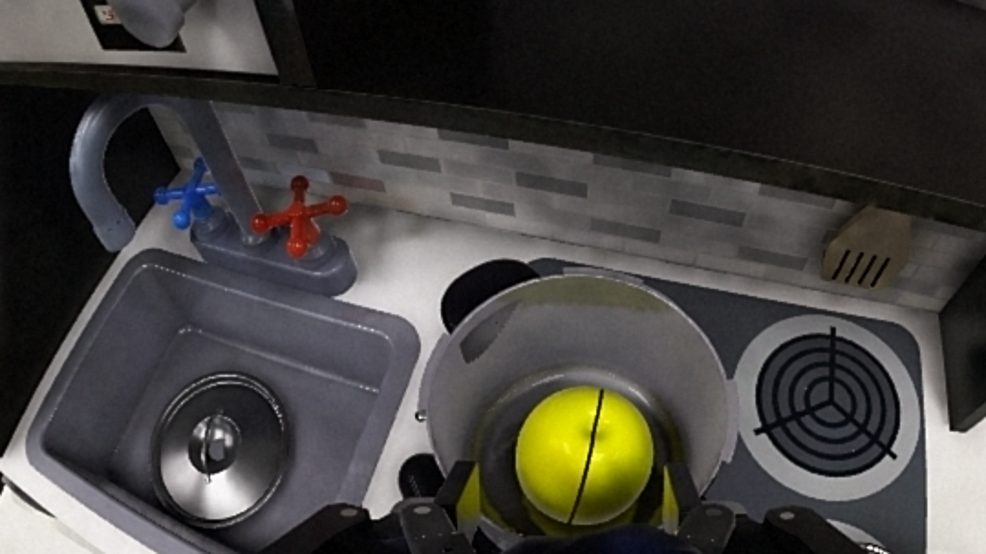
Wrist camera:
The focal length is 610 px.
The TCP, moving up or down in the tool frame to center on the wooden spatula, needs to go 0.085 meters up.
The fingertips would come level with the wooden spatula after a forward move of 0.113 meters.
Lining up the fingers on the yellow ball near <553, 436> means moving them 0.008 meters left and 0.003 meters up.
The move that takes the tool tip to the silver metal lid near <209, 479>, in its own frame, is 0.248 meters left, 0.079 meters down and 0.145 meters forward.
